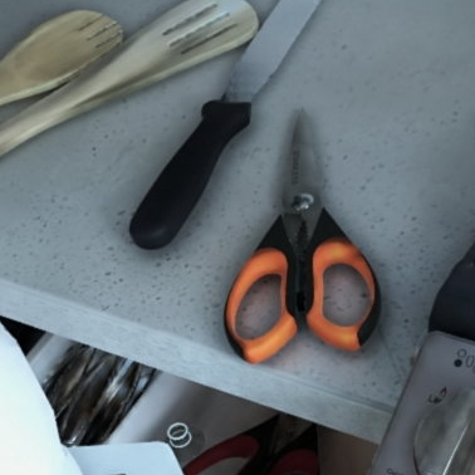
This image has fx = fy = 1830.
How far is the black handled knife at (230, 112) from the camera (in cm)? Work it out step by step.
Physical span ≈ 3.0 cm
Opposite edges: (211, 100), (248, 124)
Apparent span = √((248 - 211)² + (124 - 100)²) = 44 px
Depth = focal length · physical span / apparent span = 1830 · 3.0 / 44 = 124.8 cm
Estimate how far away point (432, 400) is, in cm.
96.7
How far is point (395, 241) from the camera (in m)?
1.083
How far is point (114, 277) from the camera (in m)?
1.113
